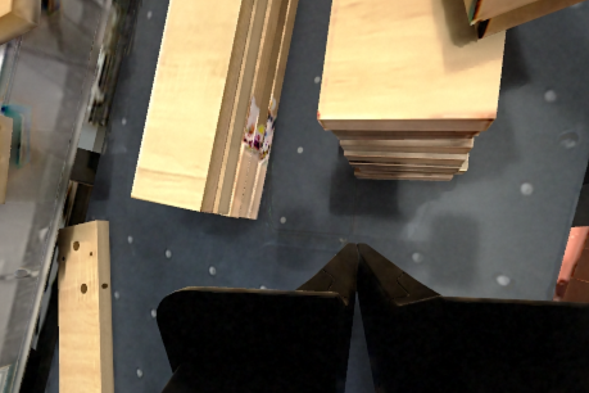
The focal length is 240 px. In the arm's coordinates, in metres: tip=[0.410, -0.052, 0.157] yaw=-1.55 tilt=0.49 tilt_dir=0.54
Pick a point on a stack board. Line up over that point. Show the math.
Stack board: pixel (186, 121)
Going straight down, the gripper lands at: (382, 244)
Offset right in the picture ≈ -0.176 m
Offset up in the picture ≈ 0.111 m
Picture right, in the arm's axes = (cos(yaw), sin(yaw)) = (cos(-1.55), sin(-1.55)) = (0.021, -1.000)
Picture up, in the arm's axes = (-sin(yaw), cos(yaw)) = (1.000, 0.021)
Move = offset right × picture right + offset up × picture up = -0.176 × (0.021, -1.000) + 0.111 × (1.000, 0.021) = (0.107, 0.178) m
Target = tip + move = (0.410, -0.052) + (0.107, 0.178) = (0.517, 0.126) m
Length of the move = √(0.107² + 0.178²) = 0.208 m
Lined up before the move (within 0.02 m)? 0.208 ≥ 0.02, so no
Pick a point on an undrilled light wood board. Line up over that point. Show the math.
Undrilled light wood board: pixel (262, 7)
Going straight down, the gripper lands at: (382, 244)
Offset right in the picture ≈ -0.116 m
Offset up in the picture ≈ 0.230 m
Picture right, in the arm's axes = (cos(yaw), sin(yaw)) = (cos(-1.55), sin(-1.55)) = (0.021, -1.000)
Picture up, in the arm's axes = (-sin(yaw), cos(yaw)) = (1.000, 0.021)
Move = offset right × picture right + offset up × picture up = -0.116 × (0.021, -1.000) + 0.230 × (1.000, 0.021) = (0.228, 0.121) m
Target = tip + move = (0.410, -0.052) + (0.228, 0.121) = (0.638, 0.069) m
Length of the move = √(0.228² + 0.121²) = 0.258 m
Lined up before the move (within 0.02 m)? 0.258 ≥ 0.02, so no
